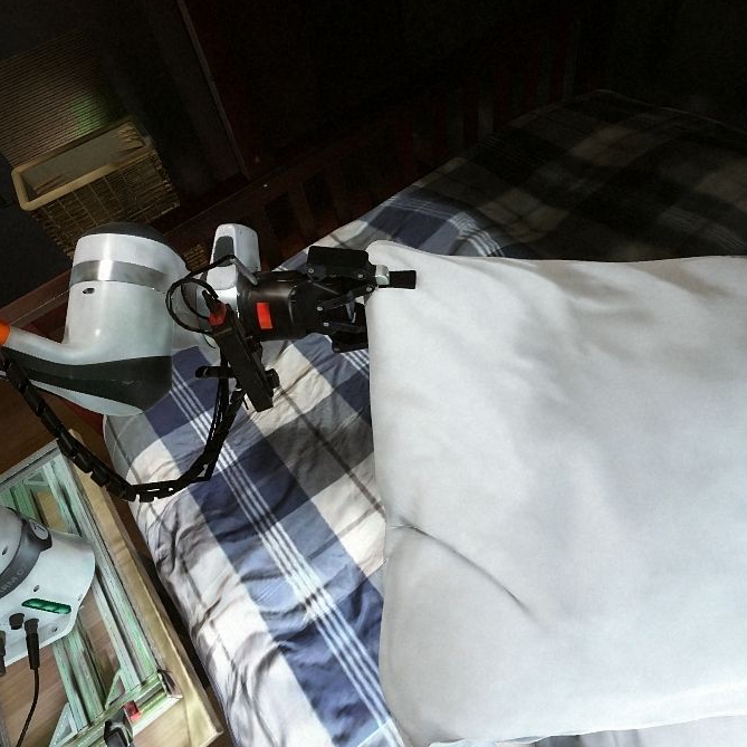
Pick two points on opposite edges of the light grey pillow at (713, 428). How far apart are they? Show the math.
Physical size ≈ 38.9 cm
Edges: (706, 256), (725, 715)
Apparent size = √((725 - 706)² + (715 - 256)²) = 459 px
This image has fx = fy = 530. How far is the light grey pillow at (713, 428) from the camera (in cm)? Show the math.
Distance = focal length × physical size / apparent size = 530 × 38.9 / 459 = 44.9 cm
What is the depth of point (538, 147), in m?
1.257
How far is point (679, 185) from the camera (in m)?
1.053
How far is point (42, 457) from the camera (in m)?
0.959
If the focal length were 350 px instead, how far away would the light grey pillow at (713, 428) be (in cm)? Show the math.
Distance = focal length × physical size / apparent size = 350 × 38.9 / 459 = 29.7 cm
